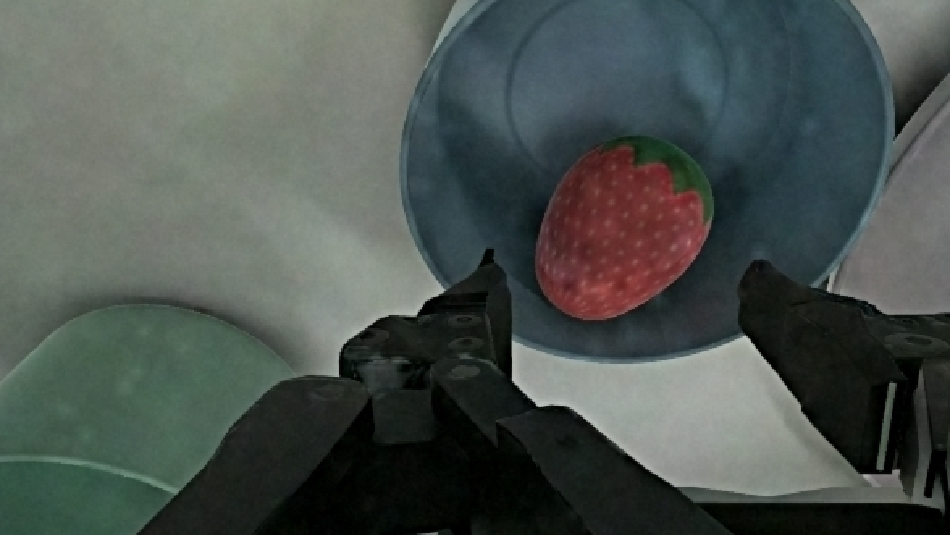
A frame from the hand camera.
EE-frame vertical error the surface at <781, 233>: up by 0.6 cm
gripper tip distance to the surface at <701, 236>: 3.3 cm
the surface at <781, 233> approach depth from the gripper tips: 2.6 cm
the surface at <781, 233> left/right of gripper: right
